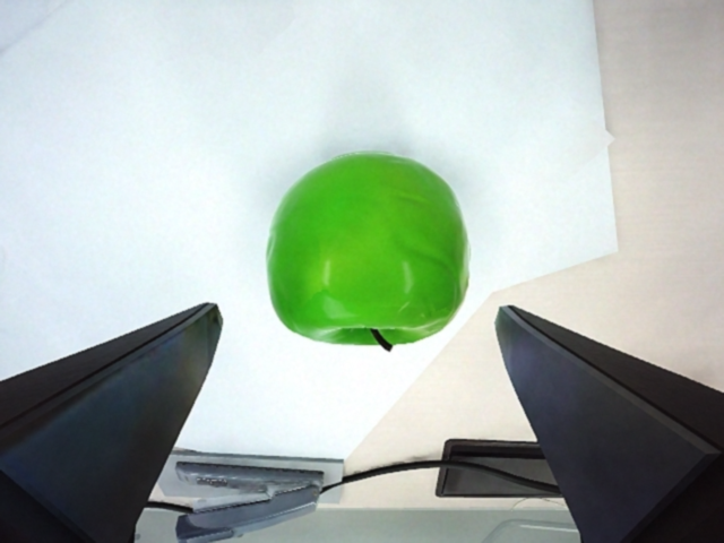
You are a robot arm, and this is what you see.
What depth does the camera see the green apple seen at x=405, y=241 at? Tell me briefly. The depth is 11.9 centimetres.
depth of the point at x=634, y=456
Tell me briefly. Approximately 6.9 centimetres.
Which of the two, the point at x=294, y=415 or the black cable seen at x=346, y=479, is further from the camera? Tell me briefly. The black cable seen at x=346, y=479 is deeper.
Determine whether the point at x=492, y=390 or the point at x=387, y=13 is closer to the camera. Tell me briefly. The point at x=387, y=13 is the nearer one.
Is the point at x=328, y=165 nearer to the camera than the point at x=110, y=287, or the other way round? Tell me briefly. The point at x=328, y=165 is the nearer one.
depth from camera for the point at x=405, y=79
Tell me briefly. The camera is 15.7 centimetres from the point at x=405, y=79.
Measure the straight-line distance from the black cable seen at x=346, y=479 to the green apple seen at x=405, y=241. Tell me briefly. 33.0 centimetres
